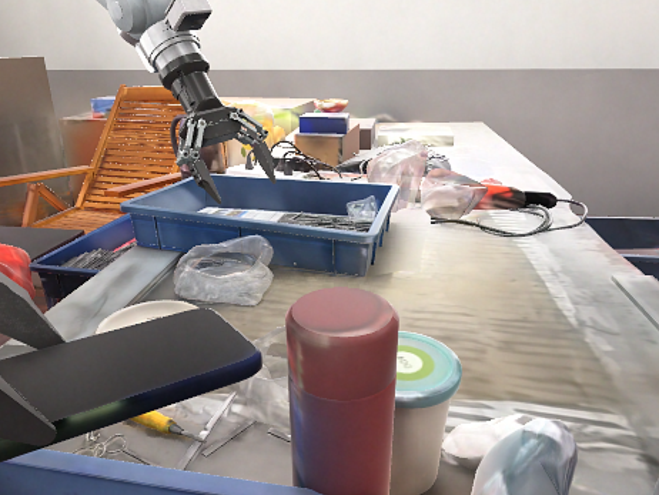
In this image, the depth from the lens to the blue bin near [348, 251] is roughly 73.8 centimetres.
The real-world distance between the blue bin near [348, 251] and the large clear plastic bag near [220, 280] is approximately 19.1 centimetres.
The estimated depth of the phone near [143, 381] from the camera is 20.5 centimetres.
